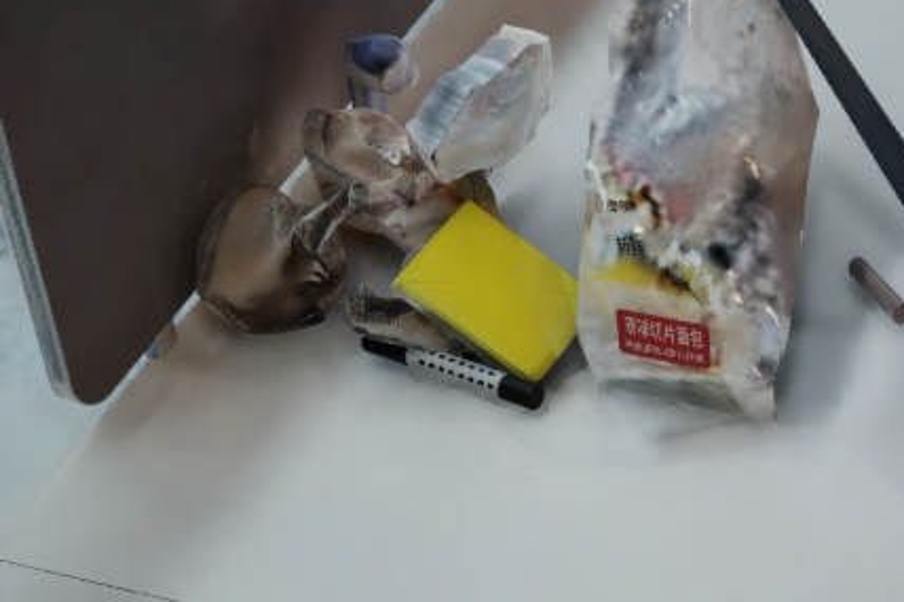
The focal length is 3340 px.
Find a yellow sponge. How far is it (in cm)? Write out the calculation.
Position in the image: (467, 275)
Endpoints: (428, 243), (565, 346)
Span in pixels = sqrt((565 - 428)^2 + (346 - 243)^2) = 171 px
True span ≈ 10.5 cm
Depth = focal length * true span / span in pixels = 3340 * 10.5 / 171 = 205.1 cm
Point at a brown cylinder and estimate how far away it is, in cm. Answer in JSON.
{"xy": [888, 301], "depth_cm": 205.1}
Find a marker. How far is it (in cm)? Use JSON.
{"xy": [427, 362], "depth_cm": 205.2}
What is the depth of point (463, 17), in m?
2.383
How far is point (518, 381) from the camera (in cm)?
202.1
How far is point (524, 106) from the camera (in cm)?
204.2
